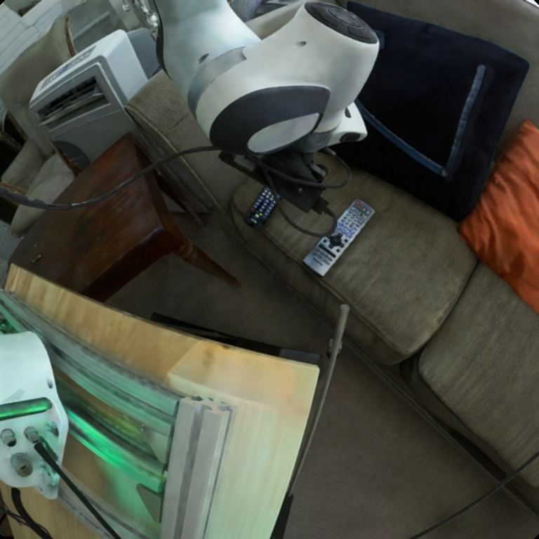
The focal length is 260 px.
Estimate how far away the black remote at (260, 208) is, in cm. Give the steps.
Physical size ≈ 4.8 cm
Edge pixels: (252, 203), (270, 215)
Size in the image = sqrt((270 - 252)^2 + (215 - 203)^2) = 22 px
Distance from the camera = focal length * physical size / size in the image = 260 * 4.8 / 22 = 56.7 cm
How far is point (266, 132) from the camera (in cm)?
18.7
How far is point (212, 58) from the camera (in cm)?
15.3
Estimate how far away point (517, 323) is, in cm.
35.5
